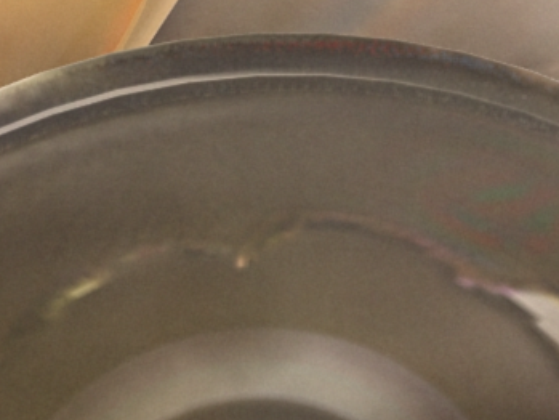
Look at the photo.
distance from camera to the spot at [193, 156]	8.6 cm
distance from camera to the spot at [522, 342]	10.9 cm
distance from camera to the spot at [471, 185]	9.0 cm
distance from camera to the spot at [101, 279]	10.2 cm
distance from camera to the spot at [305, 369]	12.1 cm
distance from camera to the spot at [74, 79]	7.3 cm
